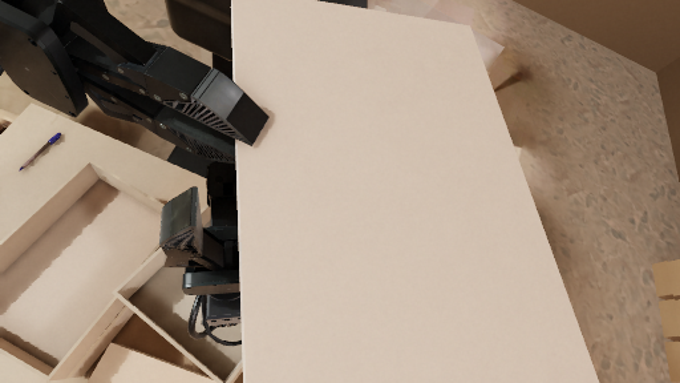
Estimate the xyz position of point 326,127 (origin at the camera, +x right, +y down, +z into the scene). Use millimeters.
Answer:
(-10, -47, 278)

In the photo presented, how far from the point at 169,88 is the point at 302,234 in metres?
0.12

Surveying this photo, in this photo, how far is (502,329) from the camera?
25.2 cm

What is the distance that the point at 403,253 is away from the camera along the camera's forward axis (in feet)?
0.83

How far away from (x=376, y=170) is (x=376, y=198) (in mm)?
22

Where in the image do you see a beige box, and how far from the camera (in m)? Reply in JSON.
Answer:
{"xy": [100, 349], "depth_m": 0.799}

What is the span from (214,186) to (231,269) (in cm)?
12.0

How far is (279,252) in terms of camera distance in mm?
229

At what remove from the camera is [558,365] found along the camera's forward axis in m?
0.25

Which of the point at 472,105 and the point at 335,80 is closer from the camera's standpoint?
the point at 335,80

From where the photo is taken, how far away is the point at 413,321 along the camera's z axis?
0.24m

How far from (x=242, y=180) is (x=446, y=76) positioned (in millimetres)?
211

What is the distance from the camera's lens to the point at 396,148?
0.949 ft

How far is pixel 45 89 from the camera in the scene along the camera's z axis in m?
0.26

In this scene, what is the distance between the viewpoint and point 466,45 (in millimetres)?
368

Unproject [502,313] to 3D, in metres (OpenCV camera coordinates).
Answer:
(0.111, 0.083, 0.257)

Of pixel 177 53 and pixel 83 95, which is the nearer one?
pixel 177 53
